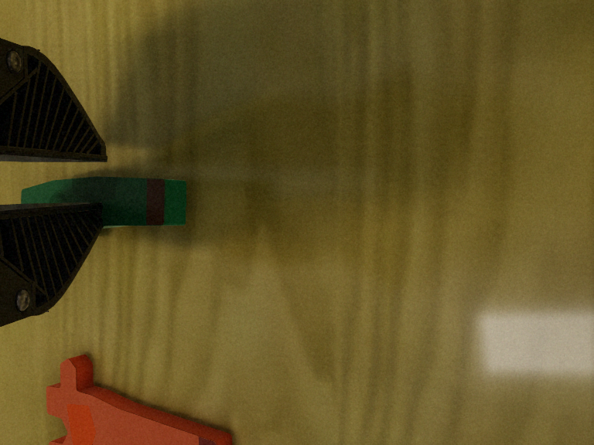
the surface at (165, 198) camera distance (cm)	17.2
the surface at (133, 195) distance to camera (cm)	18.1
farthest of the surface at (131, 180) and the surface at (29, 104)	surface at (131, 180)
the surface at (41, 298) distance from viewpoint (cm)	16.1
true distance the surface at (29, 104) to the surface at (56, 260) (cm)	3.9
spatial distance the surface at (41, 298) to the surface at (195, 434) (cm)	6.2
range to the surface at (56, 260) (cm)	16.8
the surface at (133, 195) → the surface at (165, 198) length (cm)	1.3
